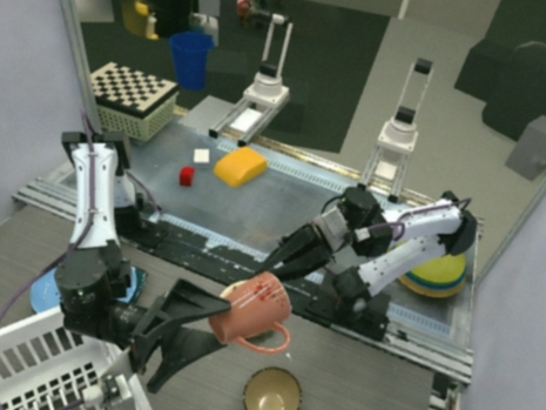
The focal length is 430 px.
Which is closest to the camera between the spot at pixel column 410, row 282 and the yellow rounded block located at column 237, row 166?
spot at pixel column 410, row 282
Which is closest to the camera between the pale green basket located at column 140, row 127 and the spot at pixel column 113, row 147?
spot at pixel column 113, row 147
Which is closest to the camera between the spot at pixel column 69, row 367 and the chess board located at column 128, row 88?
spot at pixel column 69, row 367
How far would I have to move to get from the yellow rounded block located at column 237, row 166 to the pale green basket located at column 140, row 127 in a straight line? [cm] A rough figure will do.
33
Measure how far the chess board located at column 128, row 88 and the spot at pixel column 410, row 282 are from each other. [cm] A rough figure will do.
104
